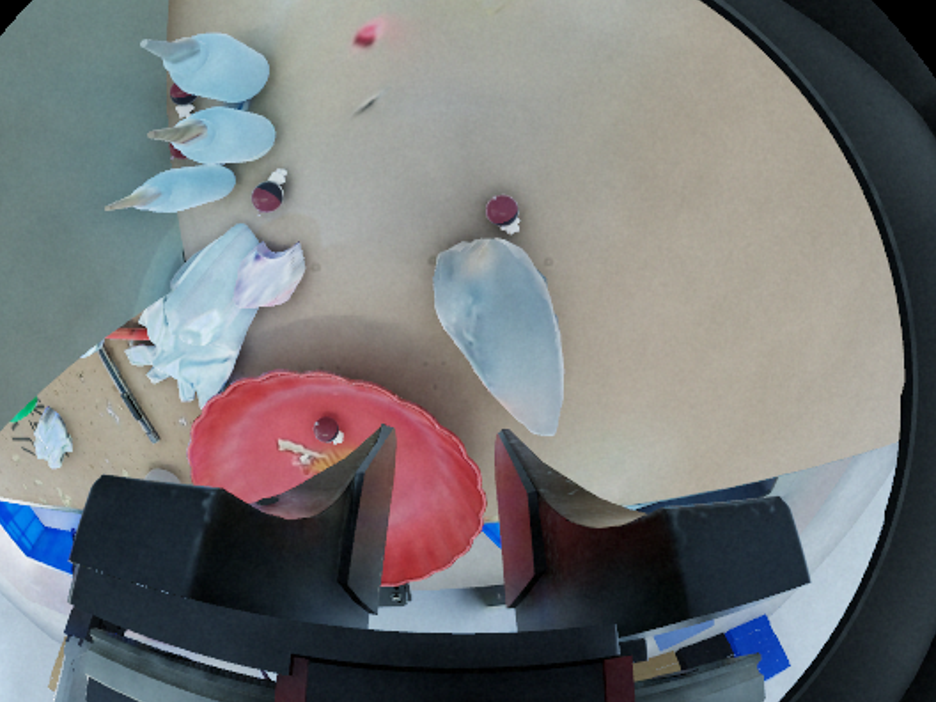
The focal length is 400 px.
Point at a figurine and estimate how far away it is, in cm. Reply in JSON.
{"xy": [270, 190], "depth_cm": 20.2}
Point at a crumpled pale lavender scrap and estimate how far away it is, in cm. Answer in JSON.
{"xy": [280, 279], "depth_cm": 23.8}
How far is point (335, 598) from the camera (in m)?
0.078
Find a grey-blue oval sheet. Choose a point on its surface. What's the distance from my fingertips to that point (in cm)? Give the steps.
Where the fingertips would meet: at (444, 425), depth ≈ 14.5 cm
Grey-blue oval sheet: at (529, 376), depth ≈ 23.2 cm
Ahead = object depth - fingertip depth = 23.2 - 14.5 = 8.7 cm
Right of the fingertips ≈ 4.8 cm
Down from the fingertips ≈ -2.4 cm
Total distance = sqrt(ahead^2 + right^2 + down^2) = sqrt(8.7^2 + 4.8^2 + (-2.4)^2) = 10.2 cm
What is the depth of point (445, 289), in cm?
21.8
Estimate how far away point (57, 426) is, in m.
0.285
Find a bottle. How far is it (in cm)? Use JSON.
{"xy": [217, 68], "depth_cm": 12.3}
